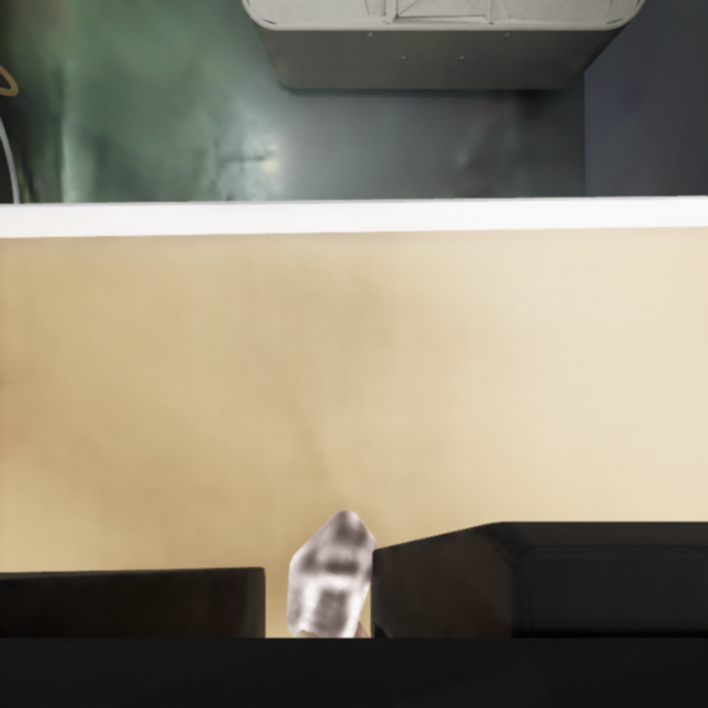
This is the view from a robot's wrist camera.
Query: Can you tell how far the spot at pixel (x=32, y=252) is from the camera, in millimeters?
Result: 108 mm
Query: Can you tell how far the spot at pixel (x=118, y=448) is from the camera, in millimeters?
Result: 111 mm
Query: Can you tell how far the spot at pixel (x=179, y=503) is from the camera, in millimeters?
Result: 112 mm
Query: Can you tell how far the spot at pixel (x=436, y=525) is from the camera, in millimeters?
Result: 110 mm
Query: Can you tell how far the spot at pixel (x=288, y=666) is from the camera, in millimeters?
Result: 19 mm
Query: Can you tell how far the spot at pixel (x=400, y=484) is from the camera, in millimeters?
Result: 110 mm
